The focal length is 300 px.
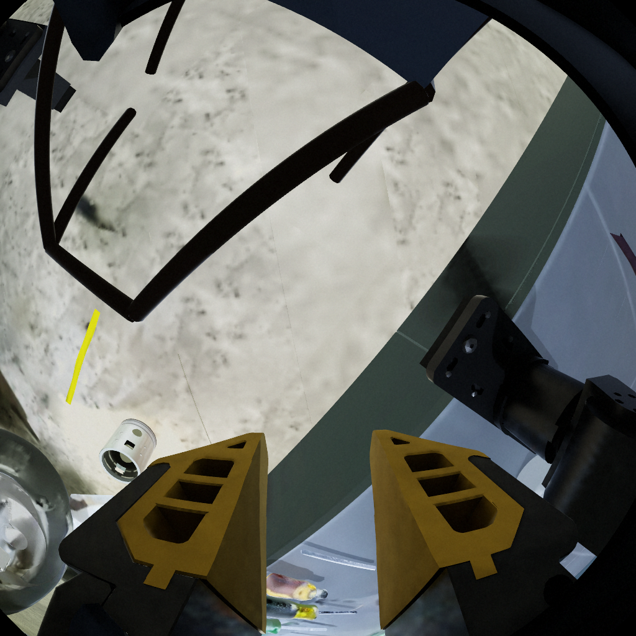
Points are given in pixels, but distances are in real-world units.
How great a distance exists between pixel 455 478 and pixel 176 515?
0.06 metres

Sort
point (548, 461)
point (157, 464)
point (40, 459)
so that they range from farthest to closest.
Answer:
point (40, 459) → point (548, 461) → point (157, 464)

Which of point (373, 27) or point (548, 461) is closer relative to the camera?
point (373, 27)

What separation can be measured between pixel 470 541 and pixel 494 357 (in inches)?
7.25

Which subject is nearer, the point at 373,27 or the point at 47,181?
the point at 373,27

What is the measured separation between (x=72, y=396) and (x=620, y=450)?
0.55 meters

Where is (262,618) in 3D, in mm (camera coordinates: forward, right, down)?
(49, -15, 80)

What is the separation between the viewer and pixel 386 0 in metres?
0.09

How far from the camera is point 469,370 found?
18.4cm

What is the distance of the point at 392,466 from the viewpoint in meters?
0.06

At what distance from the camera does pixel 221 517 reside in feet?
0.14

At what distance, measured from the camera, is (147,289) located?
0.533 ft

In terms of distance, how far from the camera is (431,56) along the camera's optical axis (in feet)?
0.32

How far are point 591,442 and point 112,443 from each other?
435mm

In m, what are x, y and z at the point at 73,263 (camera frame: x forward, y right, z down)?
(0.182, -0.199, -0.045)

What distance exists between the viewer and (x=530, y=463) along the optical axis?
26.8 cm

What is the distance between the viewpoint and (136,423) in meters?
0.33

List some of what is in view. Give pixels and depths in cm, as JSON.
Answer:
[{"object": "yellow strip", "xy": [80, 357], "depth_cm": 30.5}, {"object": "stubby red yellow screwdriver", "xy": [294, 591], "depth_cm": 23.0}, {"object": "hollow cylinder", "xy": [132, 453], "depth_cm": 28.0}, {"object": "black yellow handled screwdriver", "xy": [275, 610], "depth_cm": 23.7}]
